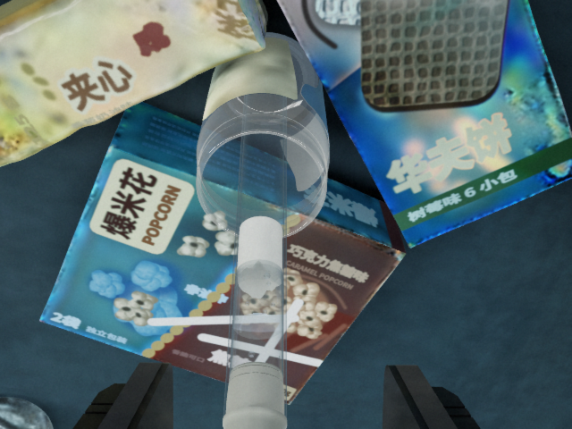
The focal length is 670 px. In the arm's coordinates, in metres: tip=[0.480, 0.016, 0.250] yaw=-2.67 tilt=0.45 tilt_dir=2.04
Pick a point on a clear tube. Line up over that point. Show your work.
Clear tube: pixel (262, 284)
Where the gripper would land: (280, 67)
Error right in the picture ≈ -0.007 m
Error up in the picture ≈ -0.033 m
Picture right, in the arm's axes = (cos(yaw), sin(yaw)) = (cos(-2.67), sin(-2.67)) = (-0.891, -0.454)
Picture up, in the arm's axes = (-sin(yaw), cos(yaw)) = (0.454, -0.891)
Move = error right × picture right + error up × picture up = -0.007 × (-0.891, -0.454) + (-0.033) × (0.454, -0.891) = (-0.009, 0.033) m
Goal = tip + move = (0.480, 0.016) + (-0.009, 0.033) = (0.471, 0.049) m
Length of the move = √((-0.009)² + 0.033²) = 0.034 m
Lined up before the move (within 0.02 m)? 0.034 ≥ 0.02, so no
